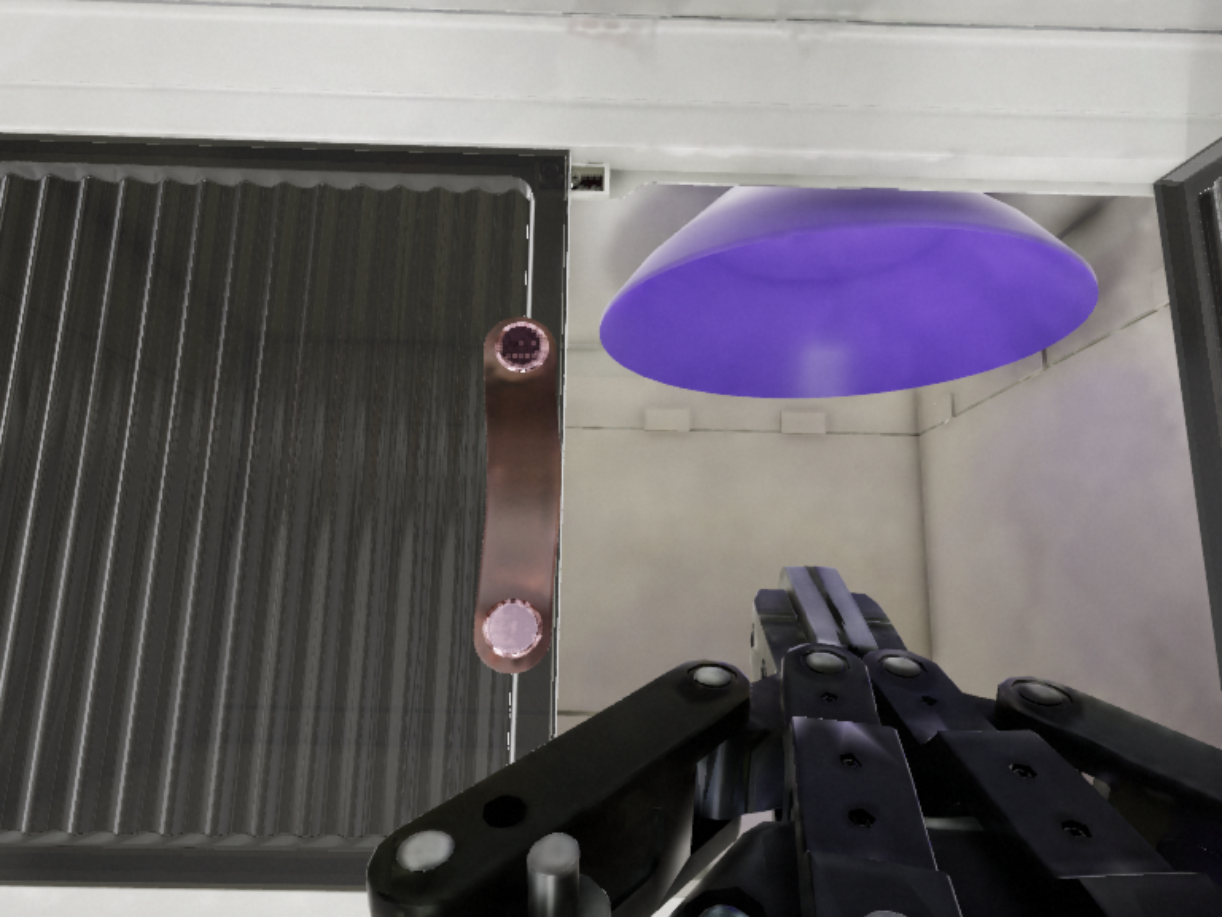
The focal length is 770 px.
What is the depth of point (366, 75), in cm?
23.1
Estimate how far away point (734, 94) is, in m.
0.23
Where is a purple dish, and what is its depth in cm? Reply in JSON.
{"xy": [691, 317], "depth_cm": 39.1}
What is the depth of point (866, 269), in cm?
38.2
